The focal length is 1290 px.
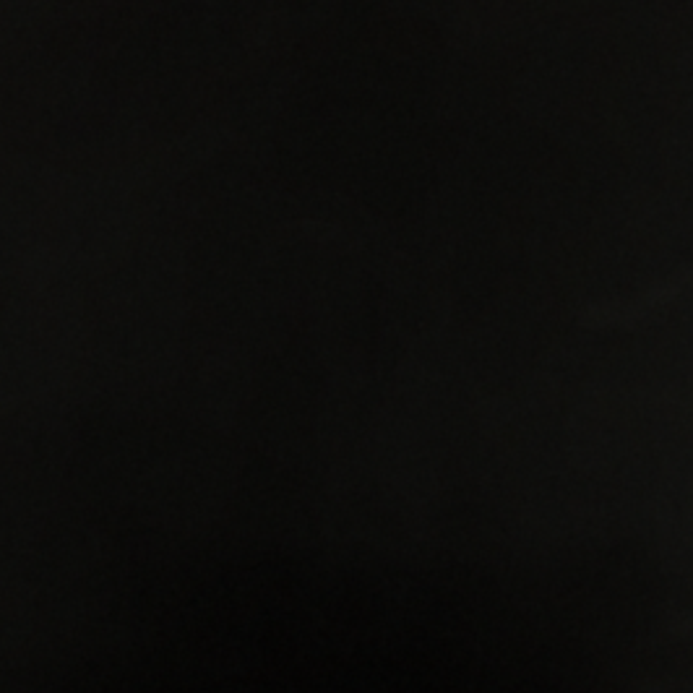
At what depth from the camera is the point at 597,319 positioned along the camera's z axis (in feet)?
0.230

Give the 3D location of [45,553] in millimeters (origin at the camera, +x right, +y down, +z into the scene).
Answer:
(-17, 12, 73)

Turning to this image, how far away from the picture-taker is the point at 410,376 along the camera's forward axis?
6.9 cm

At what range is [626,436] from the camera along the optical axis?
71mm

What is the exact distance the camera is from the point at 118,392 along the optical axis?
7.1 centimetres

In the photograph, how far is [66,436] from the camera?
0.071 metres

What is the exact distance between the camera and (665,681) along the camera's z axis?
76mm

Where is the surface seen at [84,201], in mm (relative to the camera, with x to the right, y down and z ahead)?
(-14, -8, 72)

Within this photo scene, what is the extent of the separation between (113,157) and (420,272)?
0.71 inches

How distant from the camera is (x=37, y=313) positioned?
2.82 inches

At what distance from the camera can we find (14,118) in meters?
0.074

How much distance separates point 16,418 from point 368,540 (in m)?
0.021

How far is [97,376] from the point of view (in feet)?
0.232

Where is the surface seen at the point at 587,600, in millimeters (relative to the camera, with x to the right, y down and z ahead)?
(14, 14, 72)
